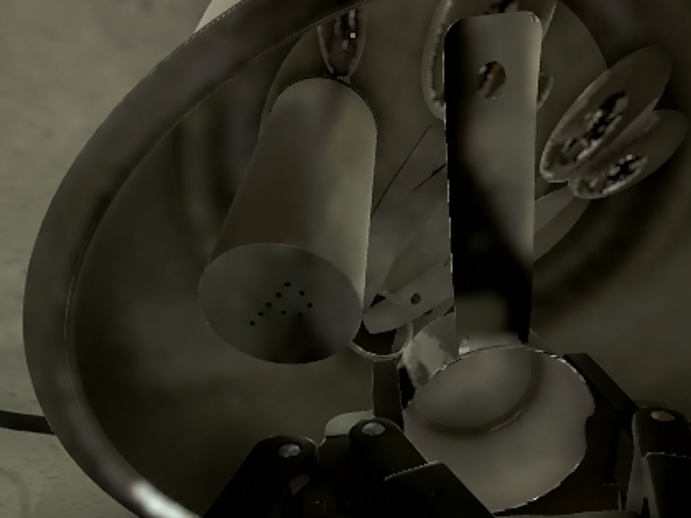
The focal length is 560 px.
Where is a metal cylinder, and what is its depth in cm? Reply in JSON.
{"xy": [282, 222], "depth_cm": 10.3}
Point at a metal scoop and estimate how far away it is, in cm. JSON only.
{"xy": [504, 436], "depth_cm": 17.9}
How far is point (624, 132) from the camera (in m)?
0.165
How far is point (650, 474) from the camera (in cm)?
10.0
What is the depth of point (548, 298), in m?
0.221
